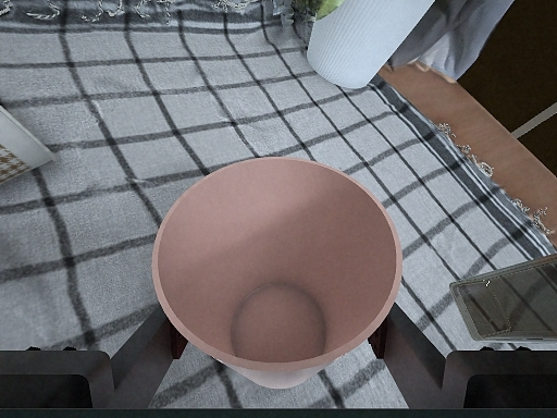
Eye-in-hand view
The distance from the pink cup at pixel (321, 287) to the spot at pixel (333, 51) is 32.2 centimetres.
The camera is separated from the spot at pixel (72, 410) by 3.7 centimetres.
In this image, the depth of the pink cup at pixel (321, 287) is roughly 14.9 centimetres.
